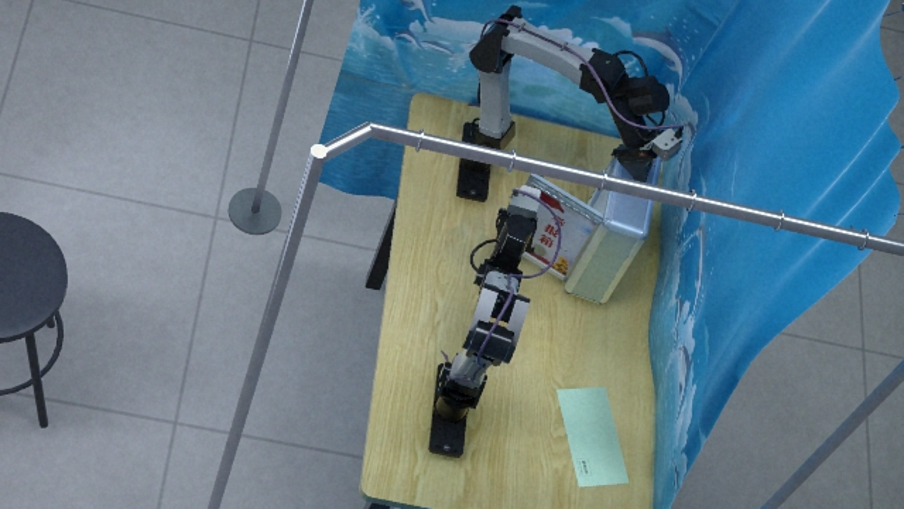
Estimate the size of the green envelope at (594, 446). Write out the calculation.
Real span ≈ 21.3 cm
Edges: (581, 388), (603, 484)
Span in pixels = √((603 − 581)² + (484 − 388)²) = 98 px
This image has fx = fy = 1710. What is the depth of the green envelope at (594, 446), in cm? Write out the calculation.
Distance = focal length × real span ÷ span in pixels = 1710 × 21.3 ÷ 98 = 371.7 cm
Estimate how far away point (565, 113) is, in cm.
389.6
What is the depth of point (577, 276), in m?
3.603
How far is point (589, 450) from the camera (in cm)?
348.4
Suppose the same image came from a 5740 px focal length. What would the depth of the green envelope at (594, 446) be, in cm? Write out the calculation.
Distance = focal length × real span ÷ span in pixels = 5740 × 21.3 ÷ 98 = 1247.6 cm
